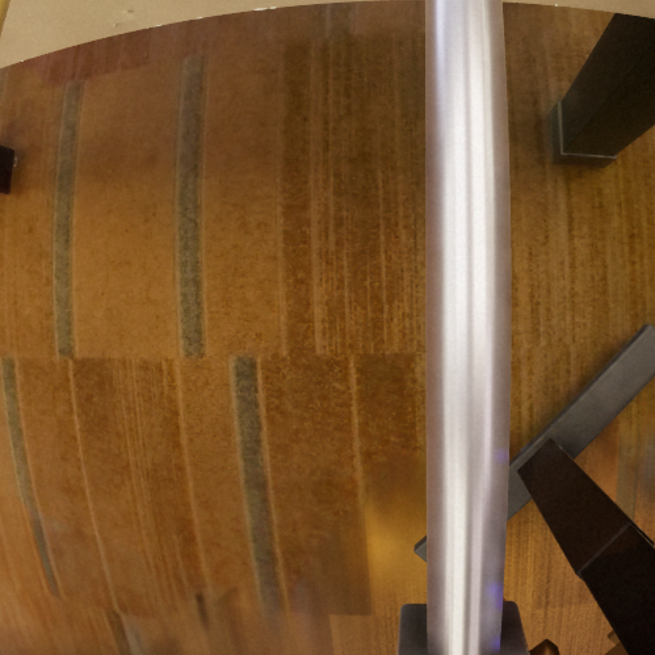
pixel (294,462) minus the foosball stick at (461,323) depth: 874 mm
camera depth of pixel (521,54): 843 mm
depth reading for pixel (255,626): 1001 mm
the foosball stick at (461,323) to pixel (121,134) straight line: 1103 mm
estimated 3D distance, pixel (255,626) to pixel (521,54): 1287 mm
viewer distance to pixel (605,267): 835 mm
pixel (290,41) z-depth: 925 mm
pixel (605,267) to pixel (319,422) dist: 595 mm
